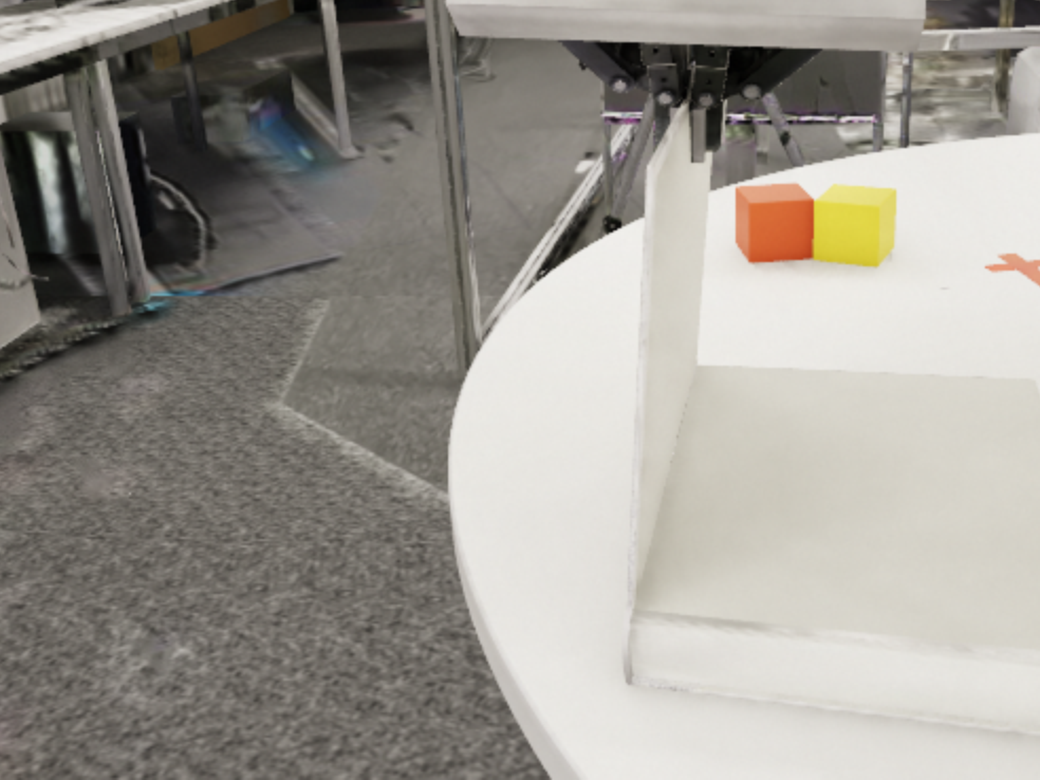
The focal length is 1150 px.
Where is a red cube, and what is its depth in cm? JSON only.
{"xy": [783, 235], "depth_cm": 89.8}
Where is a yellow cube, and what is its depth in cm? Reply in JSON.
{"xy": [844, 239], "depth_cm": 88.2}
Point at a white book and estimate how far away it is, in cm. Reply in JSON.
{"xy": [958, 580], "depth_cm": 45.7}
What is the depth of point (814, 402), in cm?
60.7
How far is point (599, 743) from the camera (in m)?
0.44
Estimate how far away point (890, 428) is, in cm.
57.5
